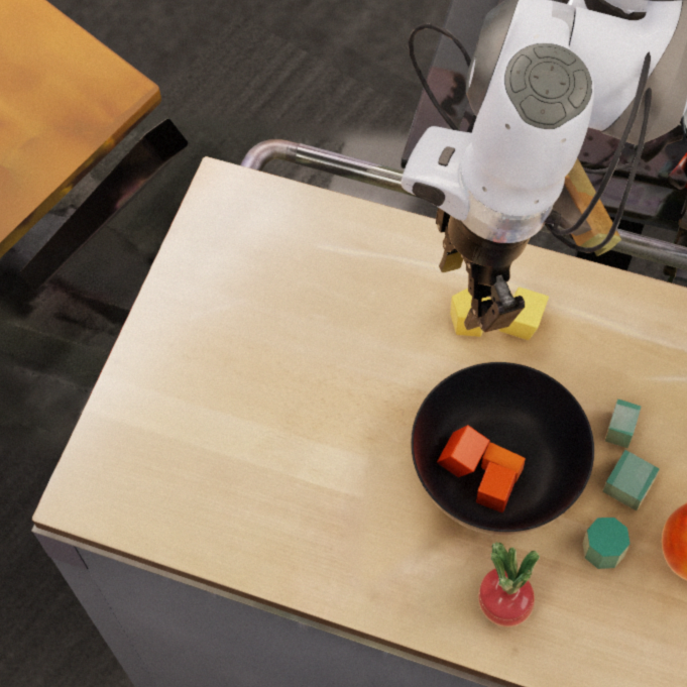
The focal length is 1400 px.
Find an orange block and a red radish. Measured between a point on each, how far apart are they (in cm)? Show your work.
Orange block: pixel (467, 443), depth ≈ 133.5 cm
Red radish: pixel (502, 586), depth ≈ 118.8 cm
Offset in the image plane ≈ 10.4 cm
Depth offset = 133.5 - 118.8 = 14.7 cm
Distance = √(offset in the image plane² + depth offset²) = √(10.4² + 14.7²) = 18.0 cm
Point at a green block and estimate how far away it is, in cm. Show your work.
Position in the image: (601, 548)
Opposite edges: (590, 561), (622, 523)
Size in pixels = √((622 - 590)² + (561 - 523)²) = 50 px
Actual size ≈ 4.9 cm
Depth = focal length · actual size / size in pixels = 1400 · 4.9 / 50 = 137.2 cm
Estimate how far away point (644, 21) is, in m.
1.167
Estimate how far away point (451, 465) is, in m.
1.343
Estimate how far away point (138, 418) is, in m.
1.410
